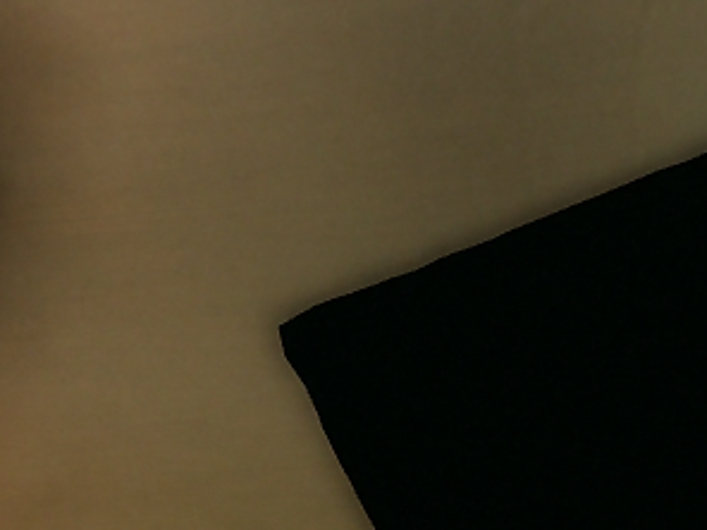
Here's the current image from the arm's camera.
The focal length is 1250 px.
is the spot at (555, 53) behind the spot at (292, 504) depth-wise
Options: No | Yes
No
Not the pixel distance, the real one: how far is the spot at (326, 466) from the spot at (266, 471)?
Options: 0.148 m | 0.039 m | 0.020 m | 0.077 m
0.020 m
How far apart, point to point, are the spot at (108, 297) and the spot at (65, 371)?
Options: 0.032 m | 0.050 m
0.032 m
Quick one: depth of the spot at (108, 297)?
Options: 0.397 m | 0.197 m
0.397 m
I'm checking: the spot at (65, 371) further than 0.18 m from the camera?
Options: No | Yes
Yes
